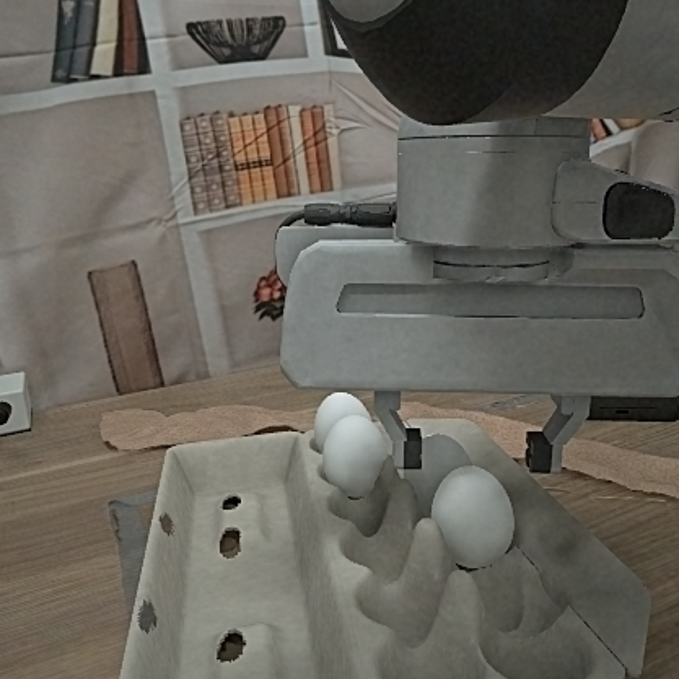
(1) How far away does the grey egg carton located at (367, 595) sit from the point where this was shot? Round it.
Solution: 13 inches
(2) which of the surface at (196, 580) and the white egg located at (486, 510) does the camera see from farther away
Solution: the surface at (196, 580)
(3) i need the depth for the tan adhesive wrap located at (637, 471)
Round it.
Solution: 19 inches
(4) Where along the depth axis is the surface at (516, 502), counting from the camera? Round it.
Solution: 15 inches
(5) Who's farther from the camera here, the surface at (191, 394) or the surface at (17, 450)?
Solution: the surface at (191, 394)
